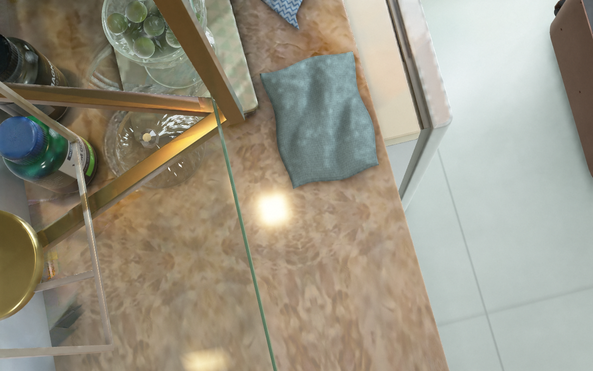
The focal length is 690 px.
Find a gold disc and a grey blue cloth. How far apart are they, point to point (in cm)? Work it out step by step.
Gold disc: pixel (24, 284), depth ~ 40.6 cm
Grey blue cloth: pixel (345, 142), depth ~ 79.5 cm
Difference in the image plane ~ 24.1 cm
Depth difference = 79.5 - 40.6 = 38.9 cm
Straight-line distance = sqrt(difference in the image plane**2 + depth difference**2) = sqrt(24.1**2 + 38.9**2) = 45.8 cm
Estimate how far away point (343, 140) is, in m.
0.797
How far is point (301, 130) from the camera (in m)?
0.800
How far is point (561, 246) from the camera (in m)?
1.620
